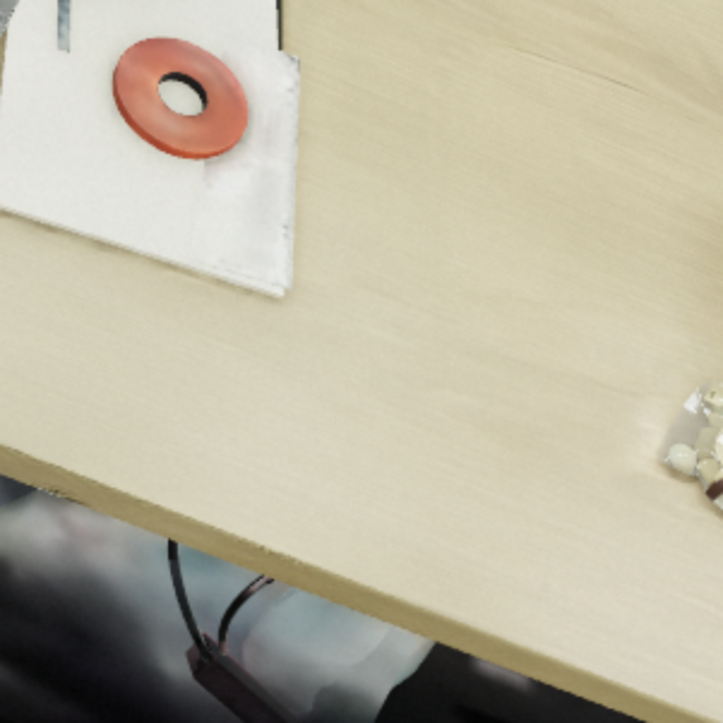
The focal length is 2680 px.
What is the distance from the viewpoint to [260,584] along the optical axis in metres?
1.983

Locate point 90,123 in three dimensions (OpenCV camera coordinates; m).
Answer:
(-0.180, -0.158, 1.771)

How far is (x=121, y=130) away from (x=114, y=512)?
28.1 centimetres

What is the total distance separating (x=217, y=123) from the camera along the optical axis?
1.809 m

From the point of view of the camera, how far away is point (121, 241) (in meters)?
1.728

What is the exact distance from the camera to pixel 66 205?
67.90 inches

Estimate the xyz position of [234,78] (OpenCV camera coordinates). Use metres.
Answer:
(-0.088, -0.195, 1.838)

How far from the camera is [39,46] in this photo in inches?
70.48

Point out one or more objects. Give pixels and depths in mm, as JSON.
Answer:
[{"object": "white paper sheets", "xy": [66, 181], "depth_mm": 1735}]

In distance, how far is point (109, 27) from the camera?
1827 millimetres

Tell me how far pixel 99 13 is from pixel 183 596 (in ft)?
1.483

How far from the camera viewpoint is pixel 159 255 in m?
1.735

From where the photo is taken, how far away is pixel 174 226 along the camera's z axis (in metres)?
1.754
